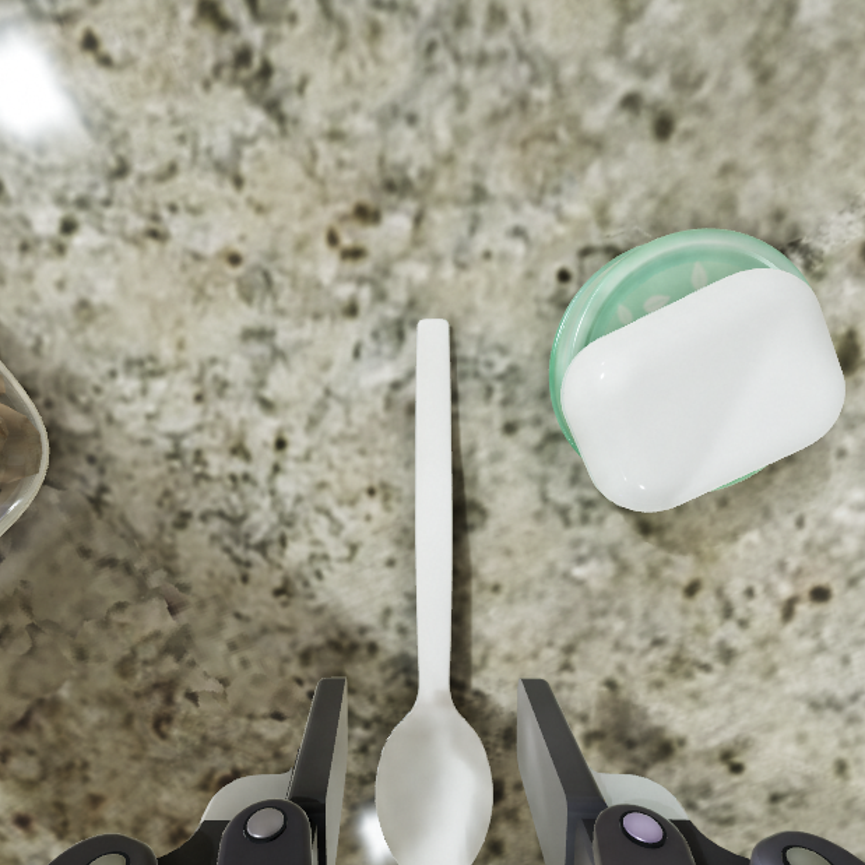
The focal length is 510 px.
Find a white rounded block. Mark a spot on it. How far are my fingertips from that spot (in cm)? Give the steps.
Where the fingertips would meet: pixel (433, 715), depth ≈ 11.6 cm
White rounded block: pixel (723, 383), depth ≈ 11.1 cm
Ahead = object depth − fingertip depth = 11.1 − 11.6 = -0.5 cm
Right of the fingertips ≈ 6.3 cm
Down from the fingertips ≈ -7.5 cm
Total distance = √(ahead² + right² + down²) = √((-0.5)² + 6.3² + (-7.5)²) = 9.8 cm
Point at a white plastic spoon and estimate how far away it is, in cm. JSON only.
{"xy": [421, 749], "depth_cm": 16.4}
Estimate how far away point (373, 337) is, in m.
0.146
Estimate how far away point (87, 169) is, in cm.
13.9
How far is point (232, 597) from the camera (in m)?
0.159
